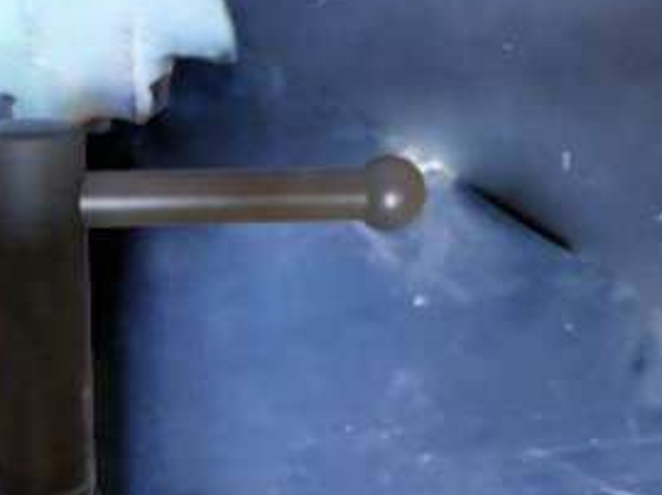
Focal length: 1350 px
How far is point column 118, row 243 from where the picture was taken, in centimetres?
22.5 centimetres.
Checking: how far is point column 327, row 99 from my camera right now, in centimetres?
22.8 centimetres.
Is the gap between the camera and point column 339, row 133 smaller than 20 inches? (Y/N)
Y.
